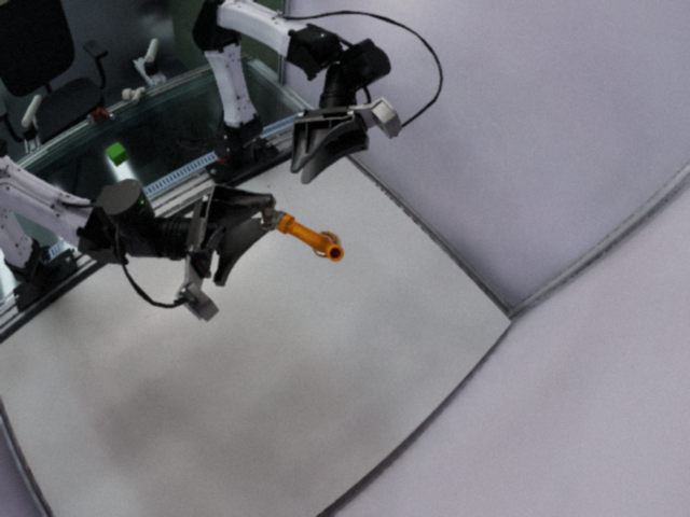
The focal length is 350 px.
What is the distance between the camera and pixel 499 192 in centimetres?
71.0

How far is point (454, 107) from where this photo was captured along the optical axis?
0.678m

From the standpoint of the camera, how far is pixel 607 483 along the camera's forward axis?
0.153 meters

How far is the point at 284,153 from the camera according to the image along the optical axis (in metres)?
0.934

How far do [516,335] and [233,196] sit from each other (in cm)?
63.5

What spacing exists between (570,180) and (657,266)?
0.956 ft

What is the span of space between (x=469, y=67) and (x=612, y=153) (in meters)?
0.319

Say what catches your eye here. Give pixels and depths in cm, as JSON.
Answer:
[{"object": "orange water faucet", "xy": [330, 245], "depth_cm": 45.1}, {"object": "grey metal tee pipe fitting", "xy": [270, 220], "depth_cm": 46.7}]

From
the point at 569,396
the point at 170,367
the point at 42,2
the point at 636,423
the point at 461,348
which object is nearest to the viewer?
the point at 636,423

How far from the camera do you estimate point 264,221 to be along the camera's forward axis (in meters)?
0.479

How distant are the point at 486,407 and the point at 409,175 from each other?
2.029 feet

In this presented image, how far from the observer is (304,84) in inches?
40.31

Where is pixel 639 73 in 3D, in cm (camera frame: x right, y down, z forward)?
(45.4, -28.5, 35.3)

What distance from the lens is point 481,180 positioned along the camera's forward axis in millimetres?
732

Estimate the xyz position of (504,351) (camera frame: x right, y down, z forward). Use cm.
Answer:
(34.0, 19.9, 68.2)

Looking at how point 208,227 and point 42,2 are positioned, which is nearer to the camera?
point 208,227

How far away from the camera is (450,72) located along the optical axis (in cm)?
63.4
